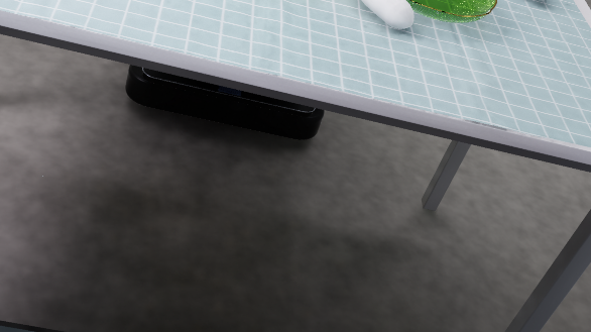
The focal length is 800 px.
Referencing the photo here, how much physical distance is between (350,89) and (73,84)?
4.194 ft

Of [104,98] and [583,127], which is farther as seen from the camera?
[104,98]

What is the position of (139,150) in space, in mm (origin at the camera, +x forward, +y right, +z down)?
(2120, -413, -40)

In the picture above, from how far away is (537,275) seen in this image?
2192 millimetres

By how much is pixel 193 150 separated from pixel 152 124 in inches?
5.62

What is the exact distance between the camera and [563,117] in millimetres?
1320

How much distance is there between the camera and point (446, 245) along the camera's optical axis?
7.155 feet

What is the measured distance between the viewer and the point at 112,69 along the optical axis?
7.756ft

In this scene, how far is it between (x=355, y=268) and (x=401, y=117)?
85.8 centimetres

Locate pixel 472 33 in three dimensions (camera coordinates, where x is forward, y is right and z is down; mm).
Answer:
(1466, 324, -242)

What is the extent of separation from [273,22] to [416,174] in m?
1.205

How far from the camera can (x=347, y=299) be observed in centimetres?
192.5

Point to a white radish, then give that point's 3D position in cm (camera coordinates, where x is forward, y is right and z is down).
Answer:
[383, 6], at (137.8, 15.2, -27.4)

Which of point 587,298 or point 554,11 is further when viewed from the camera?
point 587,298

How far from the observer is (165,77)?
7.157 ft

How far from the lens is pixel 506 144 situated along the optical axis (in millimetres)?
1255

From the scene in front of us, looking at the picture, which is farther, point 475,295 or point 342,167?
point 342,167

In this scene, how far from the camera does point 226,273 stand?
1.876 meters
